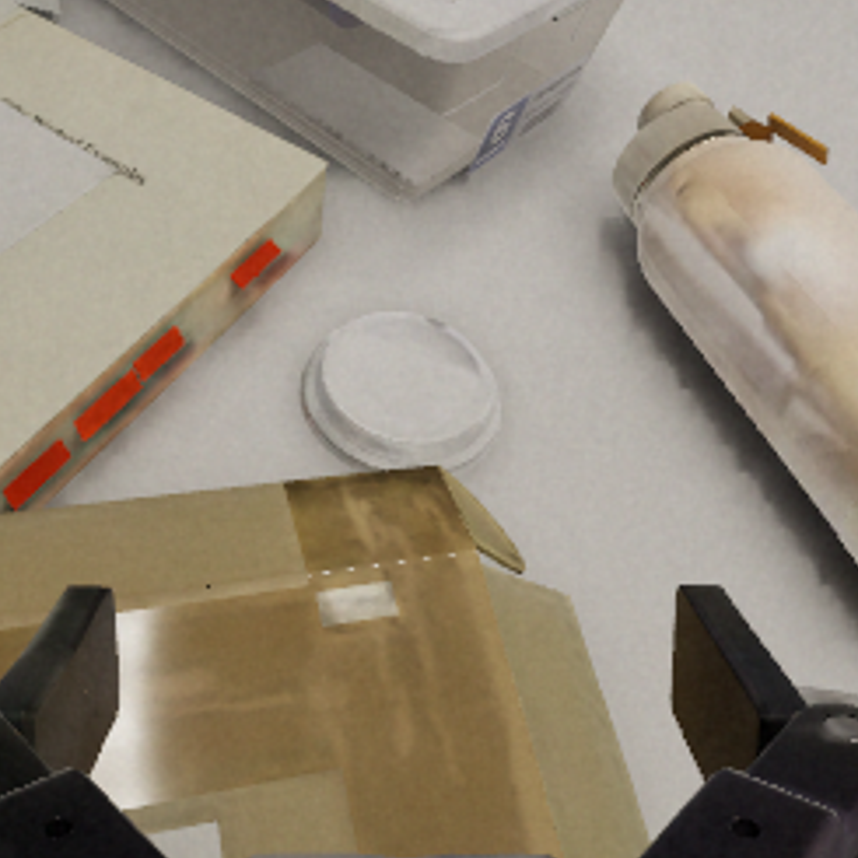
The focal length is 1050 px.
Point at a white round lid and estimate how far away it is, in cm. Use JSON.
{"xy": [404, 365], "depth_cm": 44.8}
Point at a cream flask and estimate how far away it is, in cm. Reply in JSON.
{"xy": [800, 285], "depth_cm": 42.4}
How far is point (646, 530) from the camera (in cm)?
42.9
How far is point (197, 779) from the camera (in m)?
0.284
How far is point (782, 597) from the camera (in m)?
0.417
